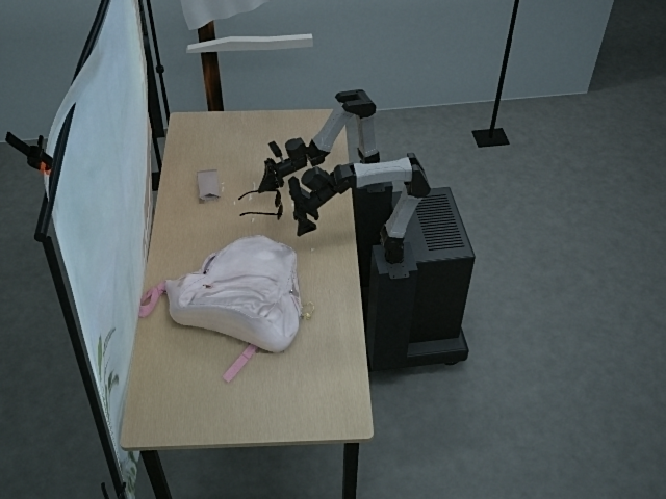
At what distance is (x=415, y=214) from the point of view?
123.15 inches

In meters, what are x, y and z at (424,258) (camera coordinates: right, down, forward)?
(0.341, 0.033, 2.968)

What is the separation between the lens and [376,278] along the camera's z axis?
2.87m

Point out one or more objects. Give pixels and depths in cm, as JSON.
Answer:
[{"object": "pale pink pouch", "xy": [208, 191], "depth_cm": 305.0}, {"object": "pale pink school bag", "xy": [257, 276], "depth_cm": 268.3}]

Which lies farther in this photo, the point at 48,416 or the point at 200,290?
the point at 48,416

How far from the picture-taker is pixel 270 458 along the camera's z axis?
3113 mm

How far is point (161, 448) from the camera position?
233.6 centimetres

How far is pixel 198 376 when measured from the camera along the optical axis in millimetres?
2493

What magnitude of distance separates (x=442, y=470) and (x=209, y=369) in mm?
1107

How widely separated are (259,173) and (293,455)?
1.13m

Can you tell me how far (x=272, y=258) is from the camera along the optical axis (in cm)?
272.2

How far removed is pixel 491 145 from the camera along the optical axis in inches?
174.39

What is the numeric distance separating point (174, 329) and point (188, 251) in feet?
1.16

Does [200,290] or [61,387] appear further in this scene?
[61,387]

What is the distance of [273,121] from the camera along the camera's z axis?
11.101 feet

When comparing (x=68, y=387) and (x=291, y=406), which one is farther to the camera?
(x=68, y=387)

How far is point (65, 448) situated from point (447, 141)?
2569mm

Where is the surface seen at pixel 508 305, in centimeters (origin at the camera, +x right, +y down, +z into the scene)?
(80.8, 25.6, 365.5)
